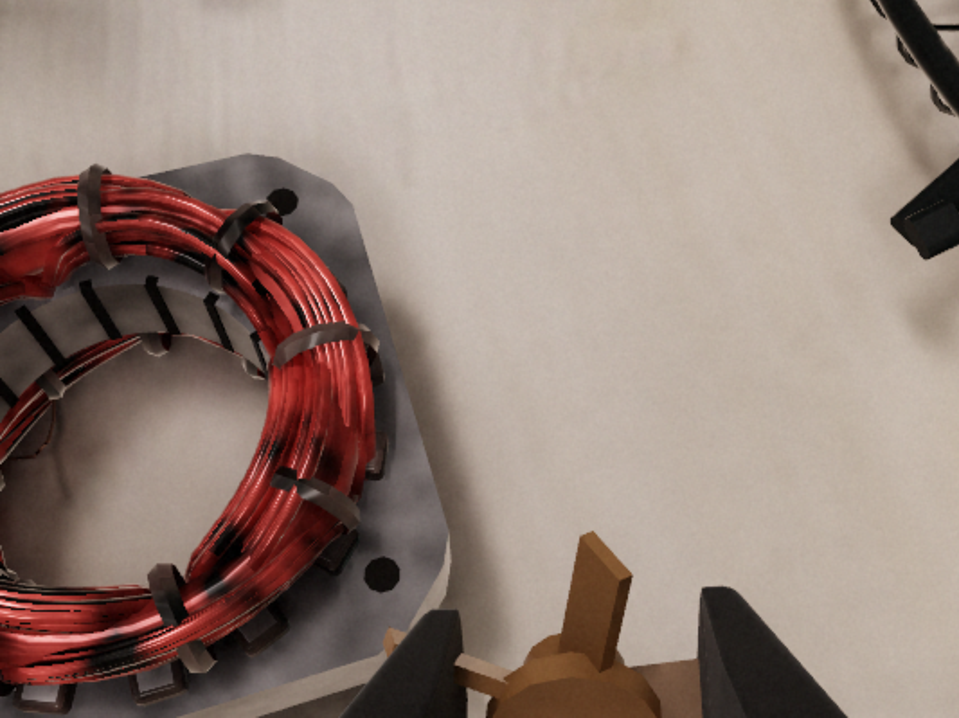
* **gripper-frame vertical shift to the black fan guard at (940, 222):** 0.004 metres up
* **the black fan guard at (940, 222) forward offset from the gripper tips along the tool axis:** 0.092 metres
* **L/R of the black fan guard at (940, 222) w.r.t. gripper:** right
